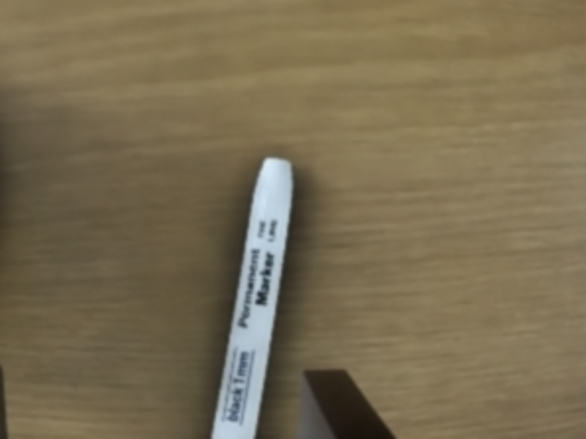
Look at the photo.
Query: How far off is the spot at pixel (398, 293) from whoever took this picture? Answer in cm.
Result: approx. 19.5cm
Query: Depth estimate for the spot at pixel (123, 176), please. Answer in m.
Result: approx. 0.182m
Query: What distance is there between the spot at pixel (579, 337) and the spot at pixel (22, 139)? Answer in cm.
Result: approx. 19.5cm
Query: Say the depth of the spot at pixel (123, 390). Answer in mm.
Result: approx. 184mm
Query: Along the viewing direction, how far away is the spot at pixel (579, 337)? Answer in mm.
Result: approx. 205mm
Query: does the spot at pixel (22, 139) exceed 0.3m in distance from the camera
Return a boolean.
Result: false
